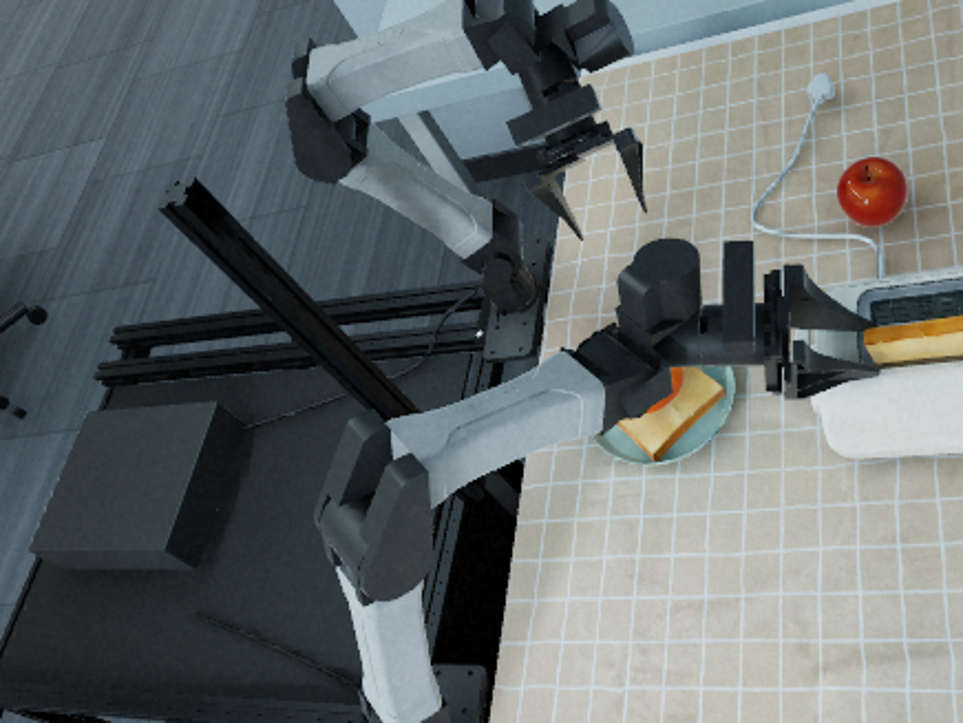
Operator: Give the depth of the toasted bread slice at pixel (884,346) relative to the camera.
Robot: about 3.1 ft
Operator: Compute the depth of the red apple at pixel (873,189) in camera coordinates.
Robot: about 3.9 ft
Operator: How far is the toasted bread slice at pixel (884,346) away from the white power cord at pixel (820,96)?
Robot: about 1.8 ft
Operator: Could you tell me how far apart the light blue-green plate at pixel (619,438) and the red apple at pixel (873,189) really are?
Robot: about 1.3 ft
Operator: What's the z-distance of the white power cord at pixel (820,96) from the camera?
Robot: about 4.4 ft
